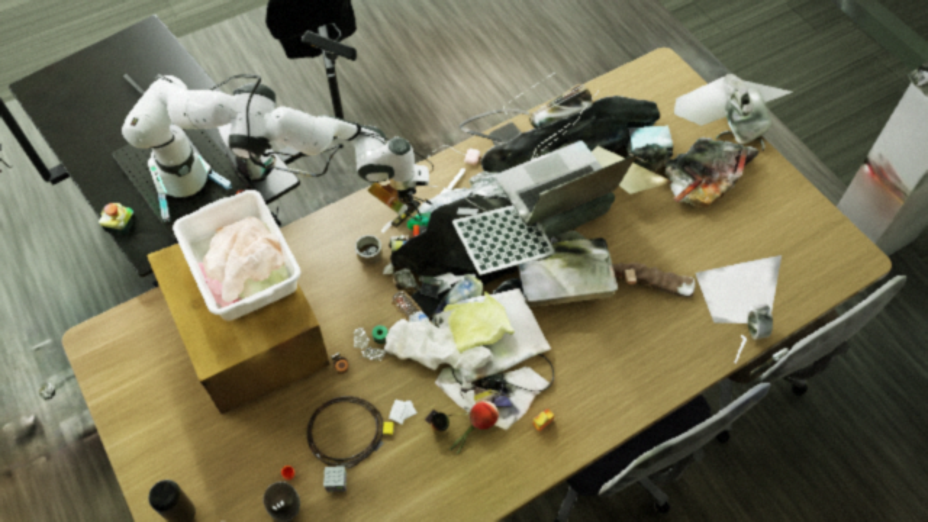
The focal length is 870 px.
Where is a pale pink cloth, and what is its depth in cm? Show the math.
Location: (231, 258)
Edges: (207, 276), (271, 234)
Size in the image = sqrt((271 - 207)^2 + (276 - 234)^2) = 77 px
Actual size ≈ 21.4 cm
Depth = focal length * actual size / size in the image = 870 * 21.4 / 77 = 241.8 cm
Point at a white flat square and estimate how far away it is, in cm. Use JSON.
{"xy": [519, 318], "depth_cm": 268.8}
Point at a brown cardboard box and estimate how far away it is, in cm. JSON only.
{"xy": [237, 369], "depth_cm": 240.1}
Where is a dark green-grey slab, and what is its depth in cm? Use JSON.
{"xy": [586, 215], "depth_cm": 287.1}
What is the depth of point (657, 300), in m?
2.783
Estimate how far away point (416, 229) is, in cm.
286.6
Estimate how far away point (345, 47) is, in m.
2.475
